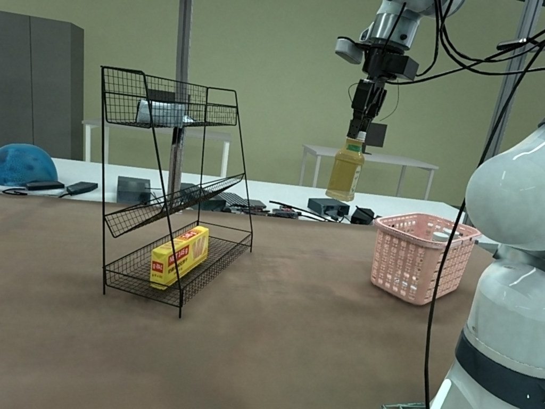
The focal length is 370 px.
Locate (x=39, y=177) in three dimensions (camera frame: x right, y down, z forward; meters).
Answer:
(-0.908, -0.107, 1.436)

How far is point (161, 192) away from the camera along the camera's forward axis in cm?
163.1

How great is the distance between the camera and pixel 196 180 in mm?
1970

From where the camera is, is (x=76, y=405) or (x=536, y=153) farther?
(x=76, y=405)

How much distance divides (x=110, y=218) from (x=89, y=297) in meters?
0.499

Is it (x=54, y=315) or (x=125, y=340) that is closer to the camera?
(x=125, y=340)

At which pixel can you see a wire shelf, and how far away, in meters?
(197,124), 0.876 meters

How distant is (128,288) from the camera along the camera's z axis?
0.793 meters

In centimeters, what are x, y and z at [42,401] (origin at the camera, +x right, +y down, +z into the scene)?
(-30.7, 26.2, 49.1)

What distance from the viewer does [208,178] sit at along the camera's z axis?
2053mm

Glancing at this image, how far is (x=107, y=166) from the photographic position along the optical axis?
6.484 feet

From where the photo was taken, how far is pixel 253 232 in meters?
1.252

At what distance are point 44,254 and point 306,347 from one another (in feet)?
2.183

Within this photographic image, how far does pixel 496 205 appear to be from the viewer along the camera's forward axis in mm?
360

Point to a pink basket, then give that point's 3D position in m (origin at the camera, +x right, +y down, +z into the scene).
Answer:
(418, 235), at (0.440, 0.092, 1.111)

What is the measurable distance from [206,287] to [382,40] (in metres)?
0.648

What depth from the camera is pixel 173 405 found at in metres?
0.514

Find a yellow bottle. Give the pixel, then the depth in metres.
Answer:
(341,188), 0.821 metres

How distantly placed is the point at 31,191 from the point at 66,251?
59.6 cm

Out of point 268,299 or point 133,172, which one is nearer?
point 268,299
